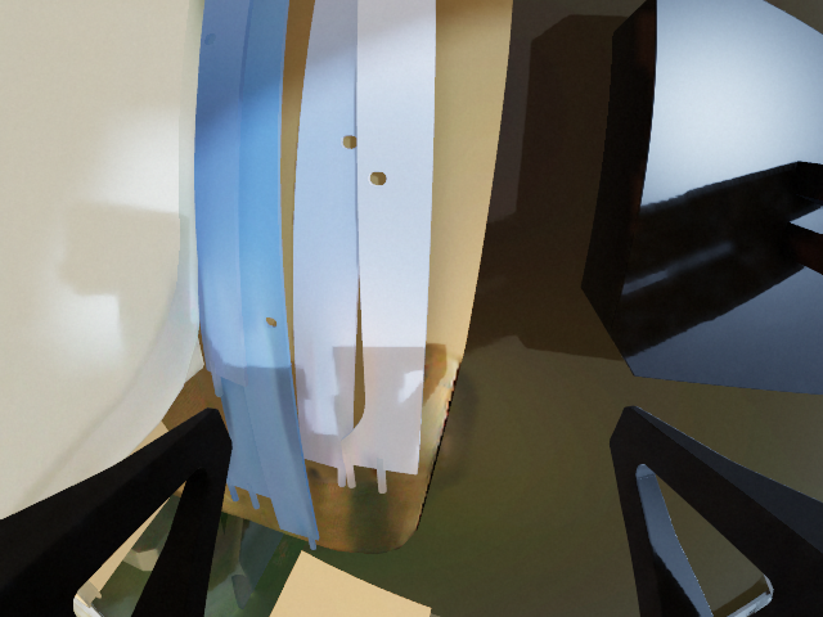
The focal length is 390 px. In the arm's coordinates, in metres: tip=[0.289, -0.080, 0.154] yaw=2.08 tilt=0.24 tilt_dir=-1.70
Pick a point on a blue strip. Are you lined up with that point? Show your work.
Blue strip: at (295, 505)
Spot straight below the gripper: (454, 314)
Error right in the picture: about -0.090 m
Error up in the picture: about -0.135 m
Picture right, in the arm's axes = (cos(yaw), sin(yaw)) = (cos(2.08), sin(2.08)) = (-0.487, 0.873)
Picture up, in the arm's axes = (-sin(yaw), cos(yaw)) = (-0.873, -0.487)
Move = error right * picture right + error up * picture up = -0.090 * (-0.487, 0.873) + (-0.135) * (-0.873, -0.487) = (0.162, -0.013) m
Target = tip + move = (0.289, -0.080) + (0.162, -0.013) = (0.451, -0.093) m
Length of the move = sqrt(0.162^2 + (-0.013)^2) = 0.163 m
Lined up (within 0.02 m)? 0.163 >= 0.02, so no
